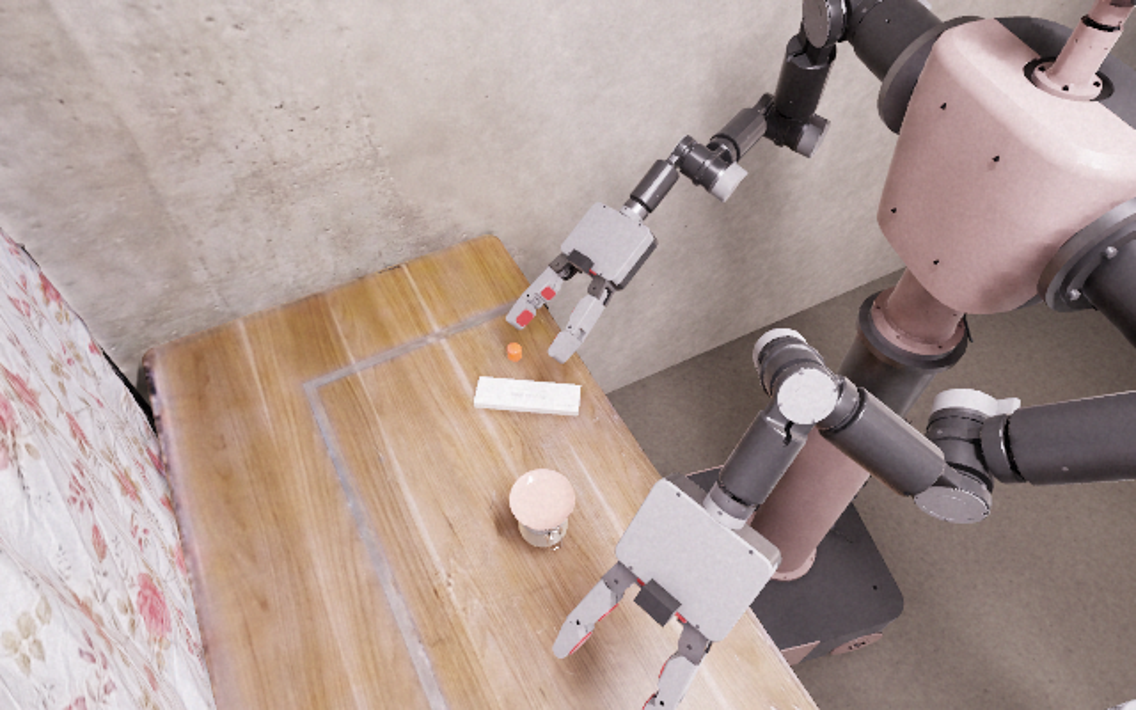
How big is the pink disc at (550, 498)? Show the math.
True span ≈ 9.9 cm
Endpoints: (509, 498), (574, 498)
Span in pixels = 574 - 509 = 65 px
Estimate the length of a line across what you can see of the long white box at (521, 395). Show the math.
True span ≈ 18.9 cm
Endpoints: (475, 391), (578, 400)
Span in pixels = sqrt((578 - 475)^2 + (400 - 391)^2) = 103 px
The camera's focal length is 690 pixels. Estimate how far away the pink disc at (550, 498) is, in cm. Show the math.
Depth = focal length * true span / span in pixels = 690 * 9.9 / 65 = 105.1 cm
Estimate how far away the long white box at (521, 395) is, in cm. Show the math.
Depth = focal length * true span / span in pixels = 690 * 18.9 / 103 = 126.6 cm
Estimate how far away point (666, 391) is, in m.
2.355
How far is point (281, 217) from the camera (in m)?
1.285
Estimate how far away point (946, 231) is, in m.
0.848
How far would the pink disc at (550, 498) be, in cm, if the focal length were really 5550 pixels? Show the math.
Depth = focal length * true span / span in pixels = 5550 * 9.9 / 65 = 845.3 cm
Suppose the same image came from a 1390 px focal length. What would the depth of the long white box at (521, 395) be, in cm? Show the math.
Depth = focal length * true span / span in pixels = 1390 * 18.9 / 103 = 255.1 cm
